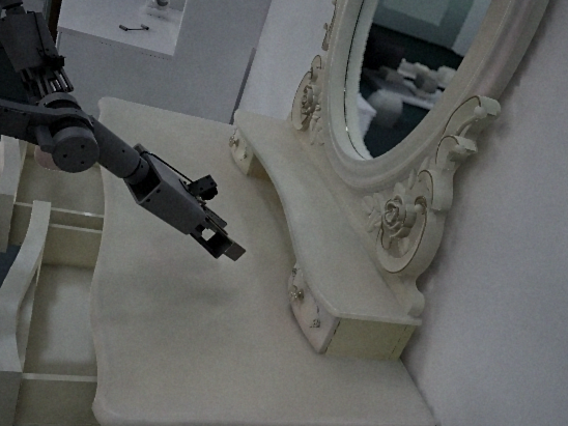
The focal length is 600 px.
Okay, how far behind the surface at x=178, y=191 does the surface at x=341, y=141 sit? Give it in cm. 40.2
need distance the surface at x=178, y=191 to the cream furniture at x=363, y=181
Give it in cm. 39.5
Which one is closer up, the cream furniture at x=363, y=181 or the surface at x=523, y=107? surface at x=523, y=107
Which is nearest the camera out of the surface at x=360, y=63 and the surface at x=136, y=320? surface at x=136, y=320
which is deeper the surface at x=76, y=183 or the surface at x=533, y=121 surface at x=76, y=183
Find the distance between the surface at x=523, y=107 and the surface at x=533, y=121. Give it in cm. 3.1
